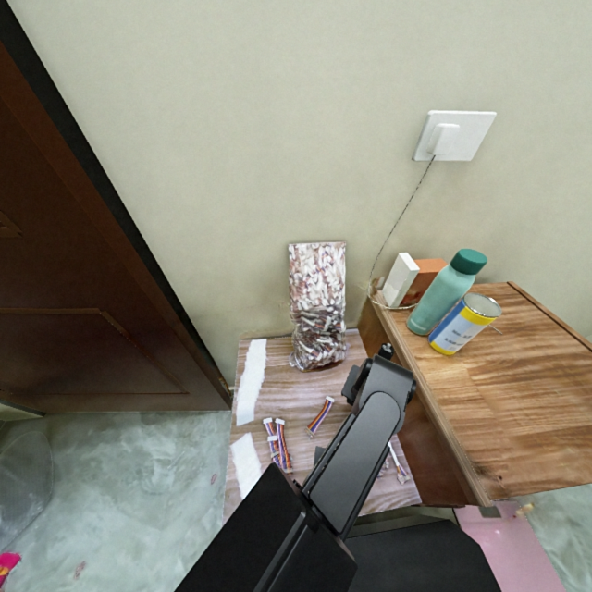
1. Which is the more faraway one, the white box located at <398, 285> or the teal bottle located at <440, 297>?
The white box
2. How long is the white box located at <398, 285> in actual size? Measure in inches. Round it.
~5 inches
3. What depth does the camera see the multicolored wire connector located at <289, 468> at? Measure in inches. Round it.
~18 inches
